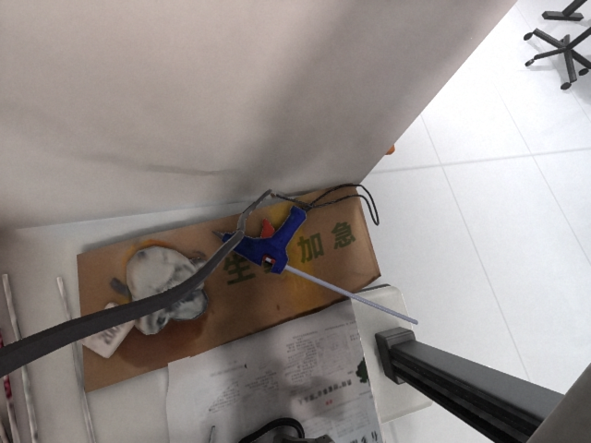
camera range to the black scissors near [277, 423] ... 29.3 centimeters
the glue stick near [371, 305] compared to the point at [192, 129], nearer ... The point at [192, 129]
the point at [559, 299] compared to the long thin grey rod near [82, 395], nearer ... The long thin grey rod near [82, 395]
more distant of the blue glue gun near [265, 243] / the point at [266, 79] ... The blue glue gun near [265, 243]
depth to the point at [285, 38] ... 13.8 centimeters
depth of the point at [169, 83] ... 15.2 centimeters
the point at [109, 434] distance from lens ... 27.5 centimeters
